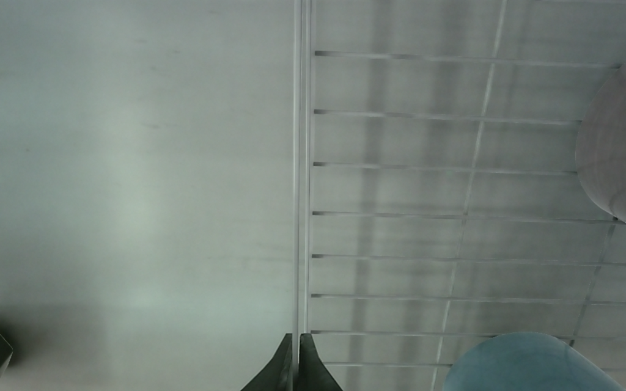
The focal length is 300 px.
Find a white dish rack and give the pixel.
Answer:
(308,294)

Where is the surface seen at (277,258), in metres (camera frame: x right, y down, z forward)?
(-0.027, 0.047, 0.225)

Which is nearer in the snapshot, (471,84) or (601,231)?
(471,84)

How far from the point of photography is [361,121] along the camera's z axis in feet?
0.639

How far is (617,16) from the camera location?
0.178m

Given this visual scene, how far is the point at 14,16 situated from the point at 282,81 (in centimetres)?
15.8

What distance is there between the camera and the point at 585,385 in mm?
146

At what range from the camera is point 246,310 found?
23.9 centimetres

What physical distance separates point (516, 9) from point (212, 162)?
8.17 inches

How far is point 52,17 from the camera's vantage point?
0.175m

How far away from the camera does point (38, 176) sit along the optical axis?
20.4cm

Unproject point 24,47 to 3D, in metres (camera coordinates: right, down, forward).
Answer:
(-0.172, -0.088, 0.179)

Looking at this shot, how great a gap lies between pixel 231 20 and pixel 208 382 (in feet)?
0.927

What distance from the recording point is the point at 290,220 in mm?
216

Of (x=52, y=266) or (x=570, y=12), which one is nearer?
(x=570, y=12)

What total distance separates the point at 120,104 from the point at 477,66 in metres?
0.224

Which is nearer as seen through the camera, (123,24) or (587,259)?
(123,24)

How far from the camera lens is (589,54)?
184 millimetres
